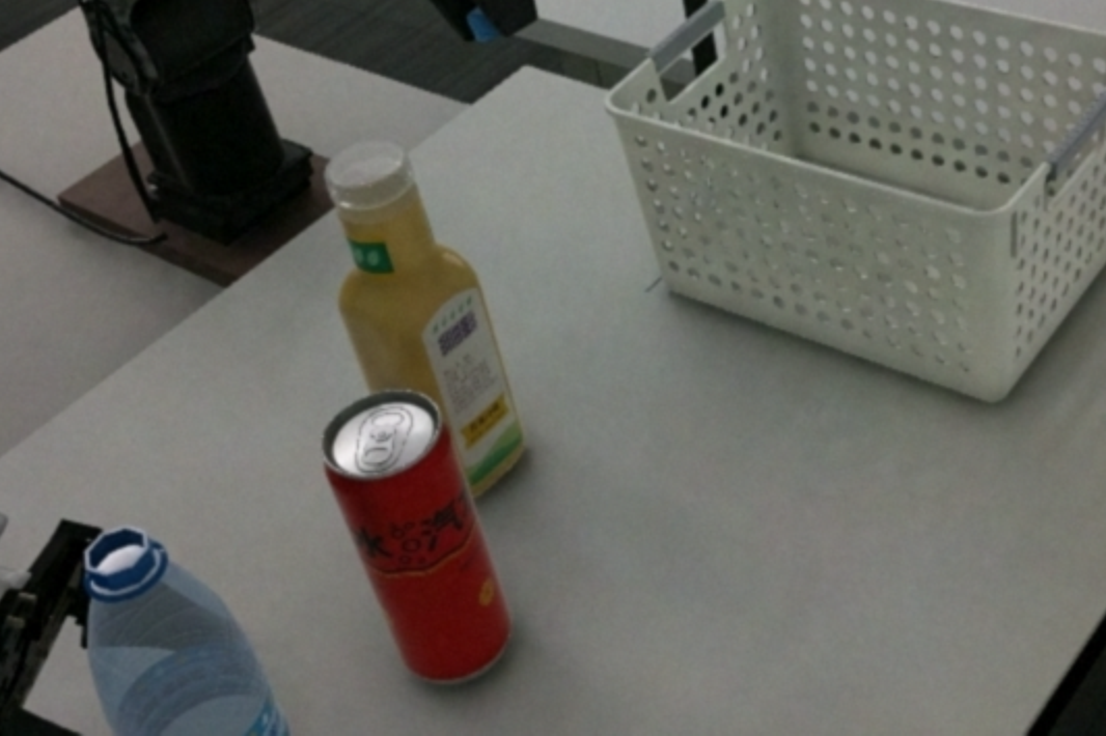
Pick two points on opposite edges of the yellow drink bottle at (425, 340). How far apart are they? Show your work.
Real size: about 7.1 cm
Opposite edges: (359, 363), (490, 319)
Apparent size = sqrt((490 - 359)^2 + (363 - 319)^2) = 138 px
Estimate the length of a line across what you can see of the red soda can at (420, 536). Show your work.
Real size: about 5.5 cm
Opposite edges: (361, 560), (477, 514)
Apparent size = sqrt((477 - 361)^2 + (560 - 514)^2) = 125 px
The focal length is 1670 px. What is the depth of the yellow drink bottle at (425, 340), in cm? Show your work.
Depth = focal length * real size / apparent size = 1670 * 7.1 / 138 = 85.9 cm
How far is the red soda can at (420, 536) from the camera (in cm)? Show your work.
Depth = focal length * real size / apparent size = 1670 * 5.5 / 125 = 73.5 cm
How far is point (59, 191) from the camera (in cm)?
127.8
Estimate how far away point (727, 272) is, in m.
0.97
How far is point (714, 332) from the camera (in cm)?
98.5
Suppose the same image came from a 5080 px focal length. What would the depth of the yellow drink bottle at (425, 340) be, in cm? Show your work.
Depth = focal length * real size / apparent size = 5080 * 7.1 / 138 = 261.4 cm
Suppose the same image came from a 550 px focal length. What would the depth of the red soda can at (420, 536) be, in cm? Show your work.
Depth = focal length * real size / apparent size = 550 * 5.5 / 125 = 24.2 cm
